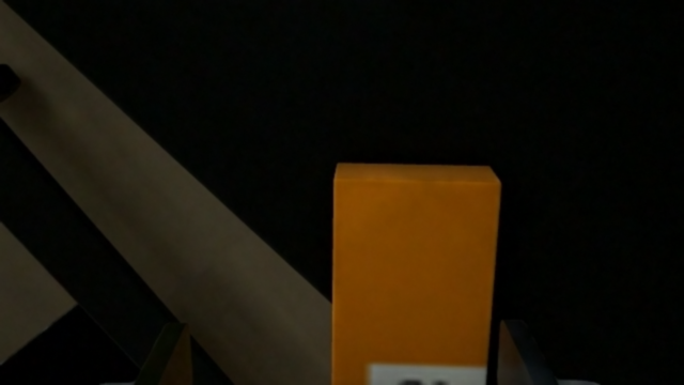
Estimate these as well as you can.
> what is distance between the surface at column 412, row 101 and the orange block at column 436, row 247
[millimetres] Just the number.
49
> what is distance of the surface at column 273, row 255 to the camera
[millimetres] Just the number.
686
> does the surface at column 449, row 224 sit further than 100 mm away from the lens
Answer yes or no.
yes
